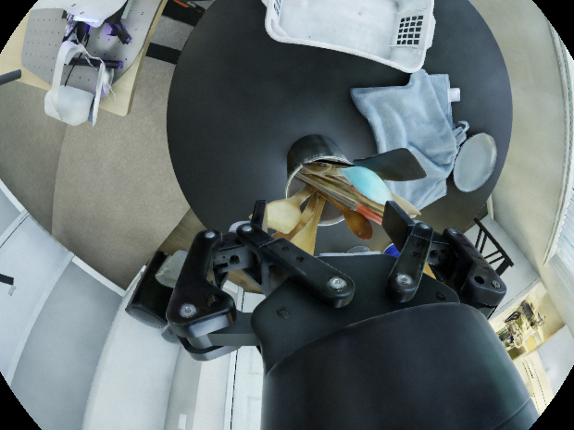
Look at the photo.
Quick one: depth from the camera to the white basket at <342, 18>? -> approximately 322mm
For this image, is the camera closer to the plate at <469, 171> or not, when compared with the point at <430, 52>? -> no
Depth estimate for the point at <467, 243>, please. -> approximately 95mm
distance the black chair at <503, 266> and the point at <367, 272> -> approximately 1255mm
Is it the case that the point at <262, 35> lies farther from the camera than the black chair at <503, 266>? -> no
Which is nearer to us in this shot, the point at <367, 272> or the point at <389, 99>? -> the point at <367, 272>
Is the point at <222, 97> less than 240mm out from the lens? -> no
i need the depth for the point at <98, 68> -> approximately 347mm
